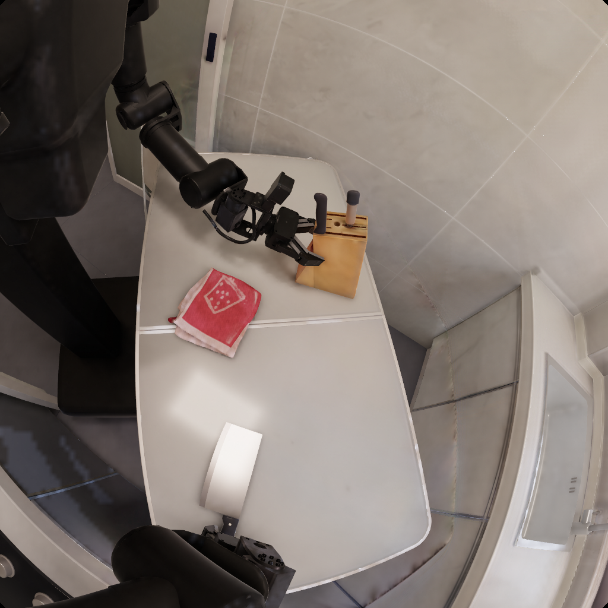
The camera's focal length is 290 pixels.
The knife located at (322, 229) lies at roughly 54.2 cm from the camera.
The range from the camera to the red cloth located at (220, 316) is 61.6 cm.
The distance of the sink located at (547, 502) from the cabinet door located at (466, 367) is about 67.4 cm.
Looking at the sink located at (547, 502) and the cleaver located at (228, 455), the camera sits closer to the cleaver.
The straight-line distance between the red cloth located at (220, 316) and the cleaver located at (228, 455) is 29.0 cm.
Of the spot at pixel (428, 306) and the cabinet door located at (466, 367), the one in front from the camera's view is the cabinet door located at (466, 367).
